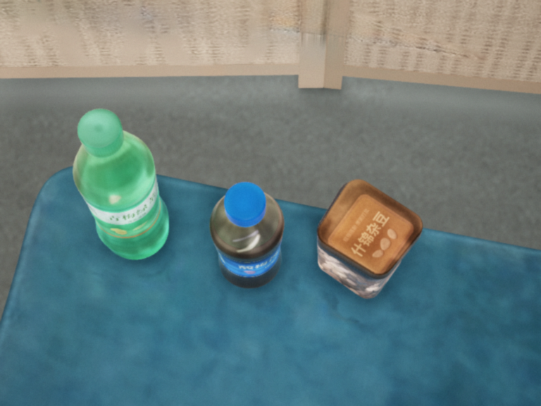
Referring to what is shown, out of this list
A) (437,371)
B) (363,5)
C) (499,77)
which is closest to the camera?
(437,371)

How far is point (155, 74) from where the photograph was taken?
6.127 feet

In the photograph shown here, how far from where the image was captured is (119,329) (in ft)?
3.237

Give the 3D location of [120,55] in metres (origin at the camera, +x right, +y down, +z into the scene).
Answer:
(-0.234, -0.230, 1.811)

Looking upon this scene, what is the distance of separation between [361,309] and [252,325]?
0.307 feet

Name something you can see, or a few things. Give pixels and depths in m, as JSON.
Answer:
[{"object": "green soda bottle", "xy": [123, 182], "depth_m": 0.857}]

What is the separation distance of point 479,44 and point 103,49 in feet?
1.879

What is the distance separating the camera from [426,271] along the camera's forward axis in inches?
39.45

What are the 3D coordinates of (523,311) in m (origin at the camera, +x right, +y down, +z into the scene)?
(0.215, 0.092, 0.988)

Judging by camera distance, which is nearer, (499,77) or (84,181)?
(84,181)

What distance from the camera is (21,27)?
1.726 metres

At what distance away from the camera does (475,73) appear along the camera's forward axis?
5.970 ft

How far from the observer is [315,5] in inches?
65.80

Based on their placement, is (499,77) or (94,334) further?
(499,77)

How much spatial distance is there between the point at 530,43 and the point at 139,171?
99.9 centimetres

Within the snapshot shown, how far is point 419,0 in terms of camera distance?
1.635 m

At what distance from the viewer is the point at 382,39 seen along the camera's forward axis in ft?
5.744

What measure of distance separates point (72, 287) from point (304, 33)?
845mm
